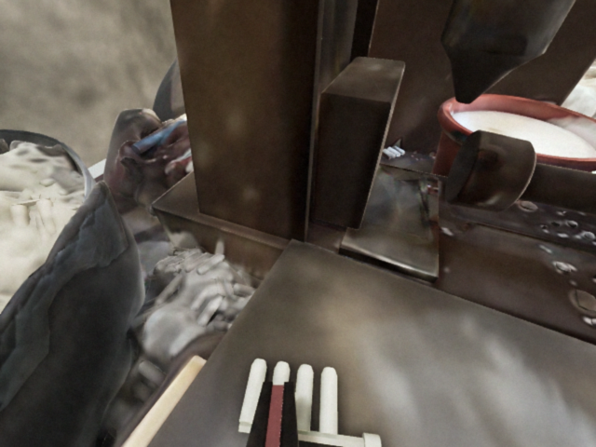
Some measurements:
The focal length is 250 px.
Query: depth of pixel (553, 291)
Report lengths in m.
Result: approx. 0.188 m
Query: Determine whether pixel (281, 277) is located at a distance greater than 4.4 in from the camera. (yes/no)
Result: yes
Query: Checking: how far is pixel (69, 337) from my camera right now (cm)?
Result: approx. 13.7 cm
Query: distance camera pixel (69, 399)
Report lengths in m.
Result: approx. 0.135 m
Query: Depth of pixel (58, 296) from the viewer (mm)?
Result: approx. 131 mm
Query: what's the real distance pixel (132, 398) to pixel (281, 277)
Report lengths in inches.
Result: approx. 4.9 in
